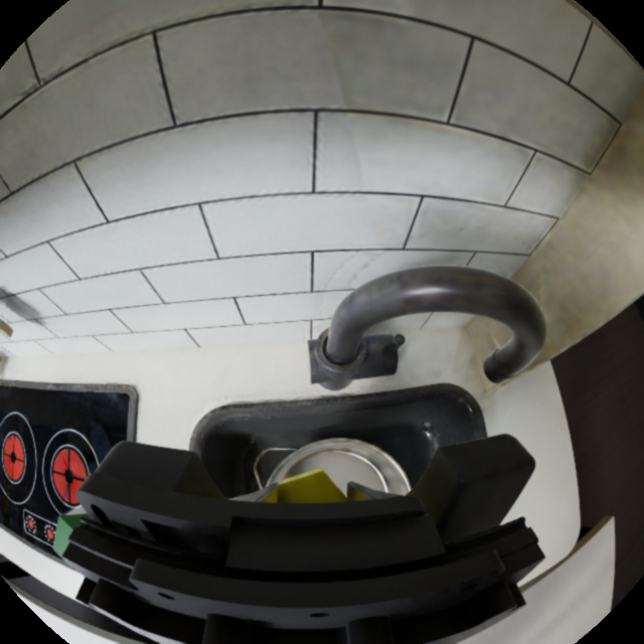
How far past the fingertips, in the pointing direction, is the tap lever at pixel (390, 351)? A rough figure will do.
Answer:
About 7 centimetres along the axis.
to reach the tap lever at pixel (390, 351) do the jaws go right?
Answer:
Yes.
